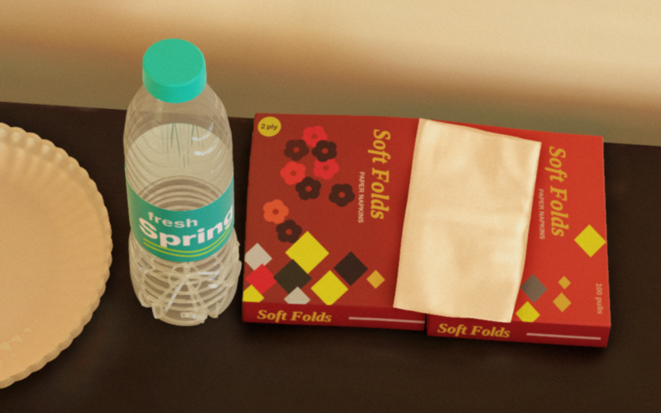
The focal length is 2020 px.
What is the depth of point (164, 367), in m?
1.141
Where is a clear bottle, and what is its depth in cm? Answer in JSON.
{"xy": [159, 165], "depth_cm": 102.5}
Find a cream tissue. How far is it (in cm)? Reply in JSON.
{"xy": [484, 175], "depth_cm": 119.3}
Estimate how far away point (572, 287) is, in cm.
115.7
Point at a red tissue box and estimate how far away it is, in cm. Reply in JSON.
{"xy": [310, 167], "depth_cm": 119.8}
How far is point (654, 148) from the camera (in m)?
1.242
